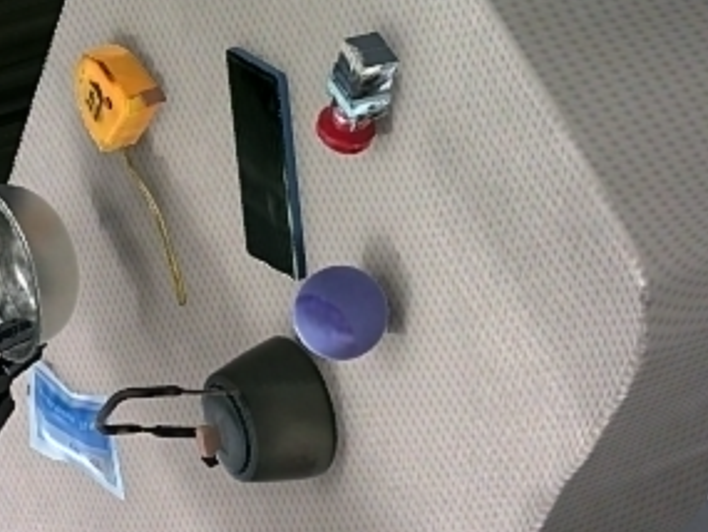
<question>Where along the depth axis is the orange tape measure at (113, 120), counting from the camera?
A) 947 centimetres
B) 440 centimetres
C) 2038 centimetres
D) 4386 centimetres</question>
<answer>B</answer>
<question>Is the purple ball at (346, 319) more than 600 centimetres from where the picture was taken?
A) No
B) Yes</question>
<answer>A</answer>
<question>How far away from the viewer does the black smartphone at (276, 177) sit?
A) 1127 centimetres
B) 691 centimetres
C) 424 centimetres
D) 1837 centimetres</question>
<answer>C</answer>
